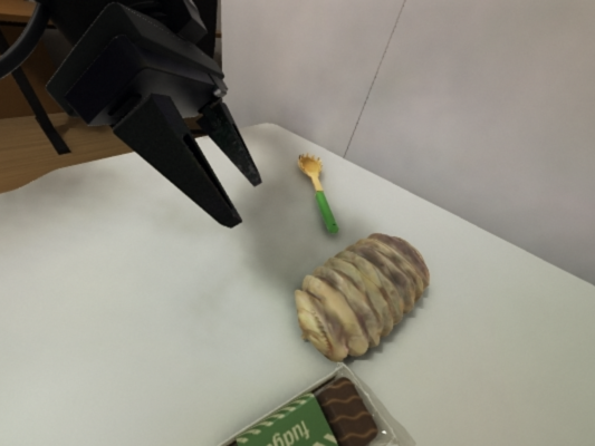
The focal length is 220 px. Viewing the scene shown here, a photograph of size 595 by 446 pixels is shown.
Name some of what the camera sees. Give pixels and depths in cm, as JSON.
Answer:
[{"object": "brown striped bread roll", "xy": [376, 296], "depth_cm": 18.2}, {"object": "spaghetti spoon", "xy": [312, 167], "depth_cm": 38.2}]

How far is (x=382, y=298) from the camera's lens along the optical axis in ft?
0.592

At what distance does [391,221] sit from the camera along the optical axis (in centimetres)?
32.3

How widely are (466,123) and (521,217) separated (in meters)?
0.148

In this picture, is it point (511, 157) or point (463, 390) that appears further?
point (511, 157)

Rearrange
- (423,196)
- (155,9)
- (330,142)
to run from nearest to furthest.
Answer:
(155,9), (423,196), (330,142)

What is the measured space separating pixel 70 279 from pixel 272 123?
47.3 centimetres

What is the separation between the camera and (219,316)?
177 millimetres

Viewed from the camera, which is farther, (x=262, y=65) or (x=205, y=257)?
(x=262, y=65)

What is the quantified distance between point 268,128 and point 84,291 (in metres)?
0.423

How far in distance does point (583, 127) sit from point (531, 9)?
13.3cm

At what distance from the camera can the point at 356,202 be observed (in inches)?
13.37

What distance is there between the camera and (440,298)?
24.3cm

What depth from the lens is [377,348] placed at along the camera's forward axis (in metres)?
0.190

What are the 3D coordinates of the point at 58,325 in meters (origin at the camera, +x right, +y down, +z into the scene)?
(-0.176, 0.075, 0.145)

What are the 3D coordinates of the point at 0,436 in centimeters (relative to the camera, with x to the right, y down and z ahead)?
(-16.3, 11.6, 10.4)

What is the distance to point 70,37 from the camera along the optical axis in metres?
0.097

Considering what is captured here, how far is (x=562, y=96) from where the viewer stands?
0.865 ft
